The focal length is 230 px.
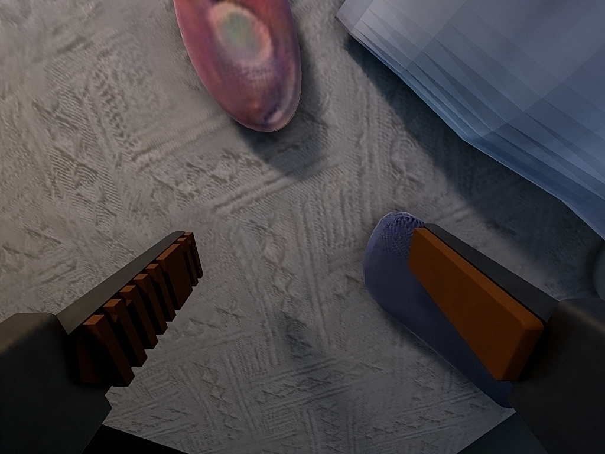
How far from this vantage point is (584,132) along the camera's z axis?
6.0 centimetres

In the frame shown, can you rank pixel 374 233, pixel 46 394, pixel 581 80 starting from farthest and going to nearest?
pixel 374 233 → pixel 581 80 → pixel 46 394

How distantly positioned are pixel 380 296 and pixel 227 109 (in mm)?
91

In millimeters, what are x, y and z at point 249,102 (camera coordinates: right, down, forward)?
(-17, -41, 74)

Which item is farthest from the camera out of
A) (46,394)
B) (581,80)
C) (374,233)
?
(374,233)

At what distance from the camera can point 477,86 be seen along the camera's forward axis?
6.4 centimetres

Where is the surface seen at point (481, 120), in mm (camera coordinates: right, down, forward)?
(53, -32, 67)

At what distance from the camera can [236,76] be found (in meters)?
0.071

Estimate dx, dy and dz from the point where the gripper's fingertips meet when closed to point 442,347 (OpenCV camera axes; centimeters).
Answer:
(6.6, 5.0, 3.4)

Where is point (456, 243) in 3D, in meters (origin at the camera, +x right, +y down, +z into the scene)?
(0.040, 0.004, 0.059)

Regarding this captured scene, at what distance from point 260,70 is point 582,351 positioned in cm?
9.2

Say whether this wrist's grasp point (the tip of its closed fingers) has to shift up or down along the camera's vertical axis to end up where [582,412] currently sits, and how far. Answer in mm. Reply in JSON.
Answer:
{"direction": "down", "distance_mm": 18}

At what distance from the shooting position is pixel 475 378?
119 millimetres

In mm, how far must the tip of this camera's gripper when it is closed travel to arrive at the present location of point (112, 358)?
50

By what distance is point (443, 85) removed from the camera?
67 millimetres

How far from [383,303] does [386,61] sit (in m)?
0.088

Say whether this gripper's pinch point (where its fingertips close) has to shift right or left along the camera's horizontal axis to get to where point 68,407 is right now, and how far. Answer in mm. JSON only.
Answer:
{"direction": "left", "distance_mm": 37}

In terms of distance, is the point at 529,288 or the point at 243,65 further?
the point at 243,65

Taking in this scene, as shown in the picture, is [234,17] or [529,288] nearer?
[529,288]

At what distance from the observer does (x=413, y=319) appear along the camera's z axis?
0.325 feet

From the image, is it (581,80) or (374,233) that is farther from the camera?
(374,233)

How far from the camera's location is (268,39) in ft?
0.223

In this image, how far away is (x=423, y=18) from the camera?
64 mm

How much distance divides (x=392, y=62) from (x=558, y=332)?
77 mm

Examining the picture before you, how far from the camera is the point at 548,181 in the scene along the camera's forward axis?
0.071 meters

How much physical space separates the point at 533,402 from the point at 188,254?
8.0cm

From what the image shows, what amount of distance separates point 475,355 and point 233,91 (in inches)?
6.11
